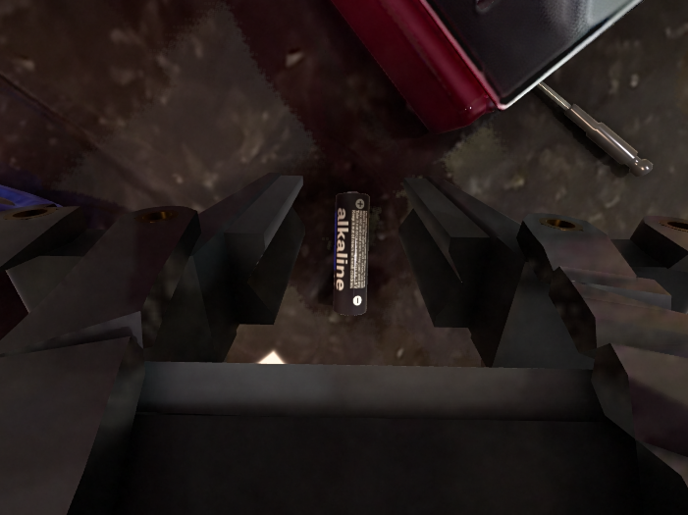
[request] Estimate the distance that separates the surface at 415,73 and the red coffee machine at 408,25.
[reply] 14 mm
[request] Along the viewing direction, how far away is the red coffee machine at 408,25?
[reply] 92 mm
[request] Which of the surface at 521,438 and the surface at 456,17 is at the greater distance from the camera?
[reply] the surface at 456,17
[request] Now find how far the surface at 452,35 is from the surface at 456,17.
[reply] 6 mm
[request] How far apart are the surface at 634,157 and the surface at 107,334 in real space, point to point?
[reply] 176 mm
